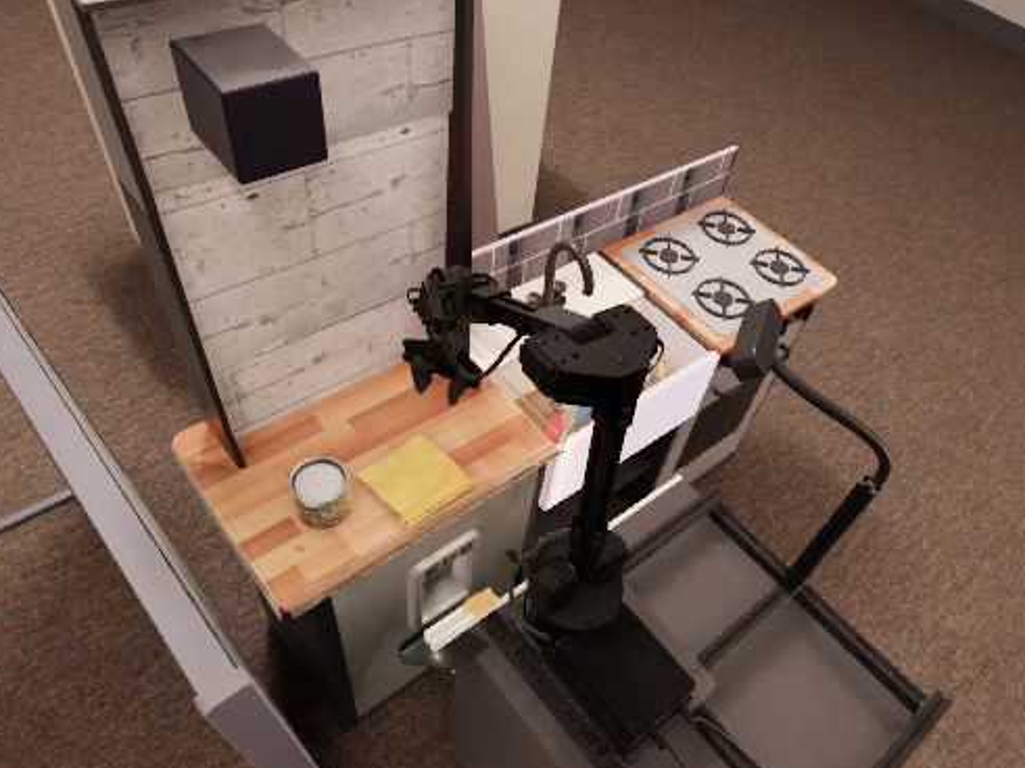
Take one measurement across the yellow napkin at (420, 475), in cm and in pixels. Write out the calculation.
Actual size ≈ 9.8 cm
Opposite edges: (384, 500), (448, 457)
Size in pixels = sqrt((448 - 384)^2 + (500 - 457)^2) = 77 px
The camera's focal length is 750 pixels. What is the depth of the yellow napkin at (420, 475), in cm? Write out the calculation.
Distance from the camera = focal length * actual size / size in pixels = 750 * 9.8 / 77 = 95.5 cm
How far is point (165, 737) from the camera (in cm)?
119.6
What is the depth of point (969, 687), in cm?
143.7
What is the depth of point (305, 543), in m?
0.858
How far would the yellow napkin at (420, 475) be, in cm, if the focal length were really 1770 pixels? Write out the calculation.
Distance from the camera = focal length * actual size / size in pixels = 1770 * 9.8 / 77 = 225.3 cm
